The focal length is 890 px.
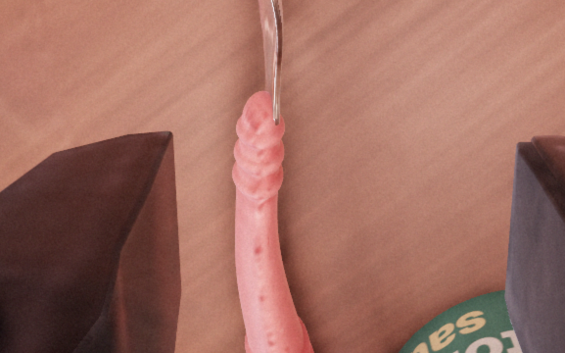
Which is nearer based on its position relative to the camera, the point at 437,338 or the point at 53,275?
the point at 53,275

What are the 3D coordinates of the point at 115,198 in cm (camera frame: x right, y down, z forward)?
(-1.5, 0.2, 7.9)

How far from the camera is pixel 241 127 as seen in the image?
0.161m

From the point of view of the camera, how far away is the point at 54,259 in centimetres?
6.9

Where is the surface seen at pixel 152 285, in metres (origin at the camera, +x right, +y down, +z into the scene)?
(-0.012, 0.010, 0.082)

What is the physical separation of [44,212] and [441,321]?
0.131 m

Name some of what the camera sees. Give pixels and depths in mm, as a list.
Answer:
- spoon [266,344]: 172 mm

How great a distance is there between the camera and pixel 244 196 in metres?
0.163

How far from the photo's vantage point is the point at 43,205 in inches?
3.08

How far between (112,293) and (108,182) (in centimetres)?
1.9

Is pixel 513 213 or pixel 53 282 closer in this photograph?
pixel 53 282

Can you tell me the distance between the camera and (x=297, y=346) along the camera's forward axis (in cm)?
17.5

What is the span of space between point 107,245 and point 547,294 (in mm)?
39

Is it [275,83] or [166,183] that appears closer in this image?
[166,183]

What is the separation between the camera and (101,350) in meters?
0.062

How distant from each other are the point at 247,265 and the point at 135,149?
0.079 meters

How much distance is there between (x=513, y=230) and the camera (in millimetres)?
95

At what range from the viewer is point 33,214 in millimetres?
77
